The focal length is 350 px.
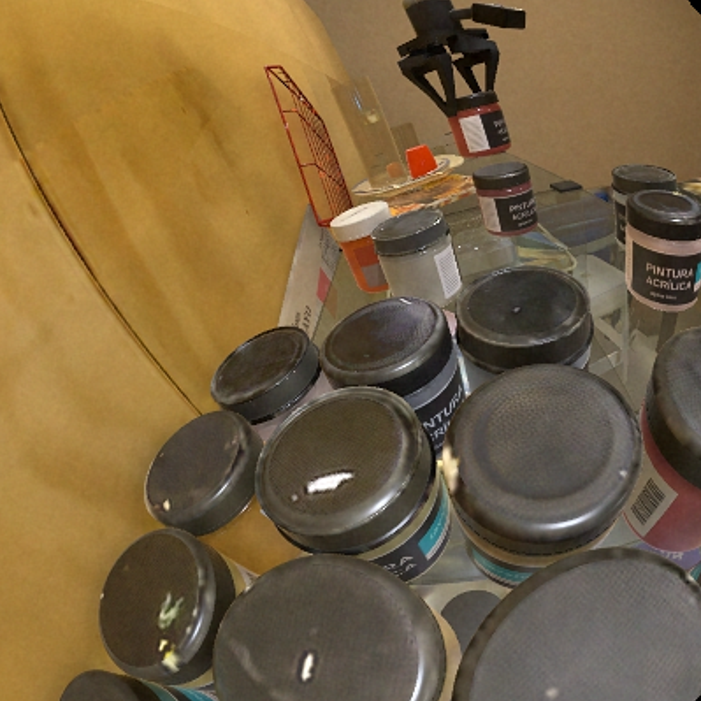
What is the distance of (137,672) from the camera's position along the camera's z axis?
0.213 ft

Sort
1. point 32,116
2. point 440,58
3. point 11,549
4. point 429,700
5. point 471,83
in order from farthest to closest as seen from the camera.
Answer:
point 471,83 > point 440,58 > point 32,116 > point 11,549 > point 429,700

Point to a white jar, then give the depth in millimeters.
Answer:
(427, 266), 273 millimeters

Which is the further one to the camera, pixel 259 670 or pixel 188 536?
pixel 188 536

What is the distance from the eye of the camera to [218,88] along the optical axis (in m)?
0.301

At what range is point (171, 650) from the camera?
0.234 feet

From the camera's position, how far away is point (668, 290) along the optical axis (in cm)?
17.2

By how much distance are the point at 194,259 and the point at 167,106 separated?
0.151m

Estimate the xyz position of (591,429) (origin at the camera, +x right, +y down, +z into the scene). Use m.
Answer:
(0.074, 0.024, 0.087)

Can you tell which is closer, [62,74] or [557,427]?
[557,427]

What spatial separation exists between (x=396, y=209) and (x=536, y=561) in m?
0.562

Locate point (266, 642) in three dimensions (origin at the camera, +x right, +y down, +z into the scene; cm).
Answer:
(-2.2, 8.2, 7.1)

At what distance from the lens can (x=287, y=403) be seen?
17.5cm

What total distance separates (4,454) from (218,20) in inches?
23.27

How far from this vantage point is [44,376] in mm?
112

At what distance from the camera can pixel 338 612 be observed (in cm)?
7.4

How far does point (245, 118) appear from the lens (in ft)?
1.153

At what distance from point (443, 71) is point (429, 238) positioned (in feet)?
0.664
